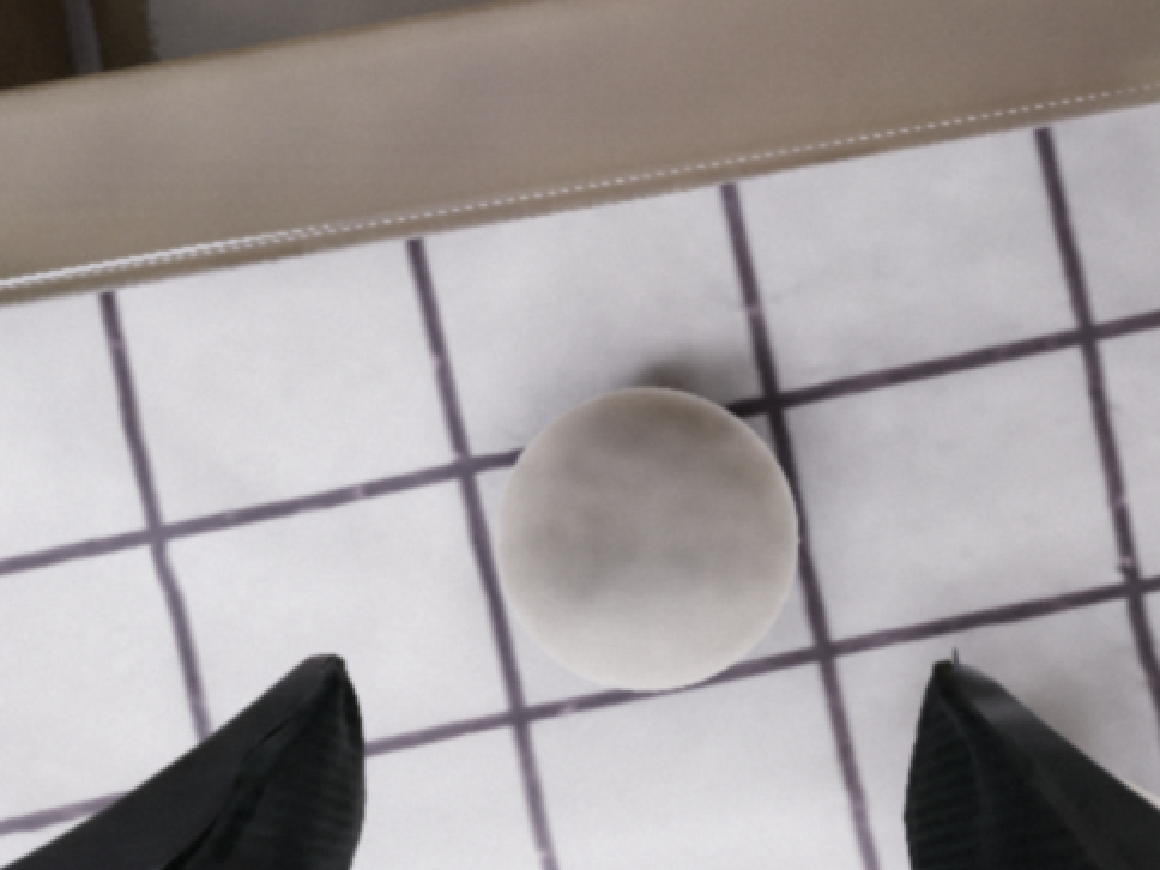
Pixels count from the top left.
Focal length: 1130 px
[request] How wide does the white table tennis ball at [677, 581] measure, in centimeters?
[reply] about 3.8 centimeters
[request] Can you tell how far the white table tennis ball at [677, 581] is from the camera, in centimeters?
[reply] about 13.1 centimeters
